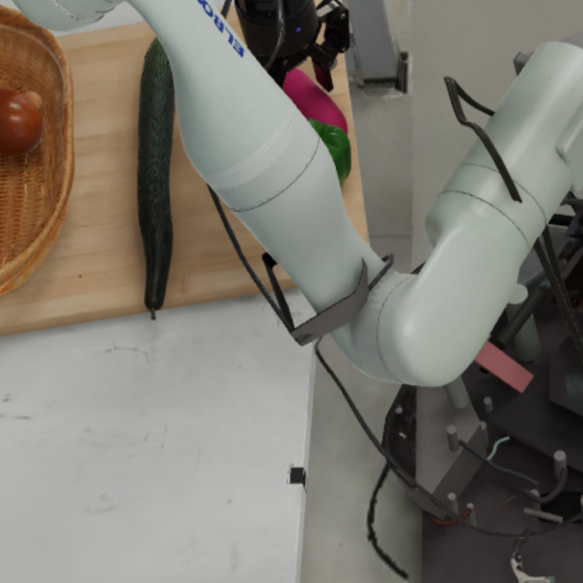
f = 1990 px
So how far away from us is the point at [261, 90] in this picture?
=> 1.53 meters
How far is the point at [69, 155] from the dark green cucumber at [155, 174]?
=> 0.09 meters
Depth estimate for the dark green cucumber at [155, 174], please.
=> 2.04 meters
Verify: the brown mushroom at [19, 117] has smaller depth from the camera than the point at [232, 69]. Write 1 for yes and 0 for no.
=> 0
